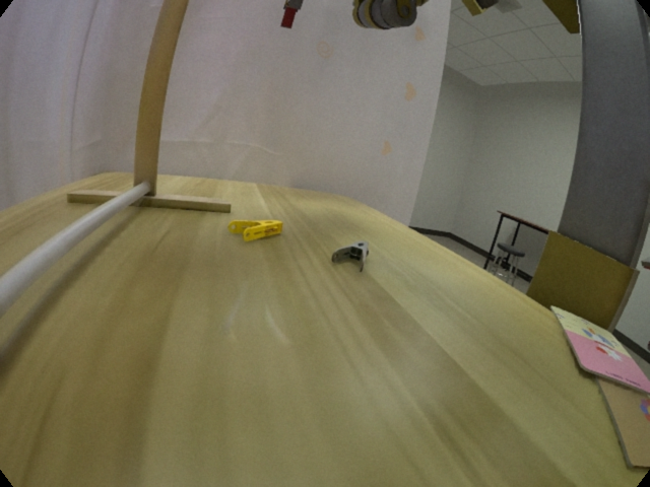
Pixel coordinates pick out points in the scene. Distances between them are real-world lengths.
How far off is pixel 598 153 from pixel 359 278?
1.159 ft

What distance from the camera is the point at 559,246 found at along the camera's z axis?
0.875ft

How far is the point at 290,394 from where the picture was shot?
91 mm

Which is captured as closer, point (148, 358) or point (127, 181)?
point (148, 358)

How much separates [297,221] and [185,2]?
30.5 centimetres

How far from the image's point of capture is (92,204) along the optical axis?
0.802ft

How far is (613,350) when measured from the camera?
0.129m

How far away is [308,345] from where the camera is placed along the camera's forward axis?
0.399 feet

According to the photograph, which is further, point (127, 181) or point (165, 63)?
point (127, 181)

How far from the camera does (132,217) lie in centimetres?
23.3

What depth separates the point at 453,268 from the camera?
0.916ft

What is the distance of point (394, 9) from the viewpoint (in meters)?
0.385

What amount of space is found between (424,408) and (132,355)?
0.121m

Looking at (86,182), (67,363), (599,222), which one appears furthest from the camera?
(86,182)

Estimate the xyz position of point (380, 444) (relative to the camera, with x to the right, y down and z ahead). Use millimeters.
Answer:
(19, 69, 74)

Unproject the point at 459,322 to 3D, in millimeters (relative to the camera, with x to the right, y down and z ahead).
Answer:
(92, 54, 166)

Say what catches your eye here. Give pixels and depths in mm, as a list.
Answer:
- wooden drying rack (165, 35): 200 mm
- grey clip (360, 255): 240 mm
- yellow clothes clip (274, 225): 263 mm

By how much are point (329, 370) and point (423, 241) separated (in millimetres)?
300
